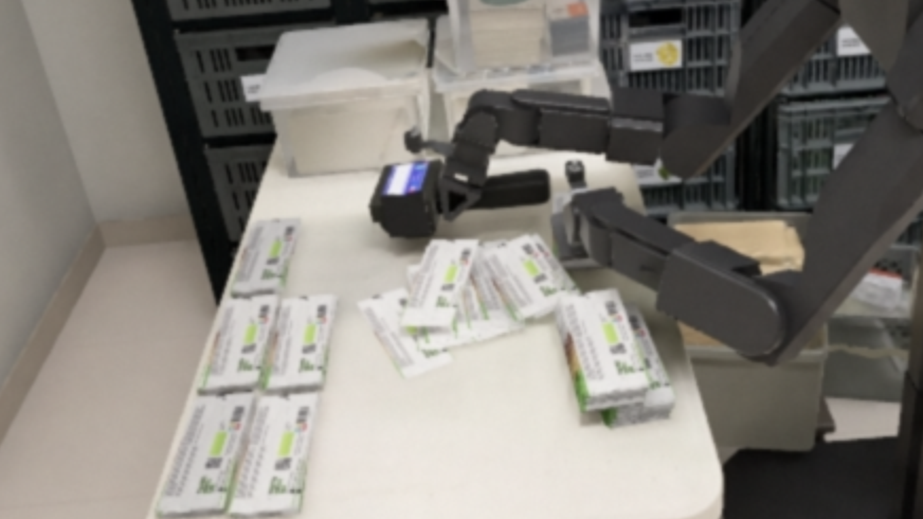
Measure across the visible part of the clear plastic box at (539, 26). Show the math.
Real size ≈ 25.1 cm
Edges: (453, 35), (598, 20)
Apparent size = √((598 − 453)² + (35 − 20)²) = 146 px
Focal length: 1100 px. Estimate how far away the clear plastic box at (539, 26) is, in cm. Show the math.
Depth = focal length × real size ÷ apparent size = 1100 × 25.1 ÷ 146 = 189.1 cm
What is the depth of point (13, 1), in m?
2.986
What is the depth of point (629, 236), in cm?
141.0
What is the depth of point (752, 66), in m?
1.551
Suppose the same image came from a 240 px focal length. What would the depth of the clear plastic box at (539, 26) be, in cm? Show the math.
Depth = focal length × real size ÷ apparent size = 240 × 25.1 ÷ 146 = 41.3 cm
